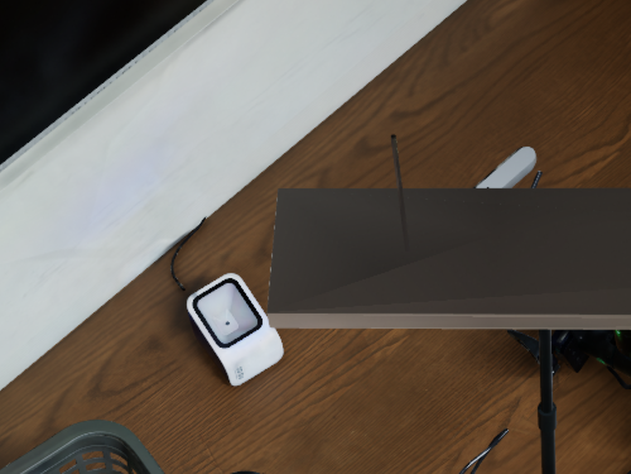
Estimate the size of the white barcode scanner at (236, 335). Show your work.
True span ~ 14.0 cm
Edges: (205, 287), (260, 372)
Span in the image = sqrt((260 - 205)**2 + (372 - 287)**2) = 101 px
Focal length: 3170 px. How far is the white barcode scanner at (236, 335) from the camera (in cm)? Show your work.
Distance = focal length * true span / span in the image = 3170 * 14.0 / 101 = 439.4 cm
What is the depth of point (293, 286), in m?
2.315
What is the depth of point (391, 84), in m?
4.636
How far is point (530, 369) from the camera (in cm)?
432.5
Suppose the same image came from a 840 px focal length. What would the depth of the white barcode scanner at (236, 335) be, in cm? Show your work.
Distance = focal length * true span / span in the image = 840 * 14.0 / 101 = 116.4 cm
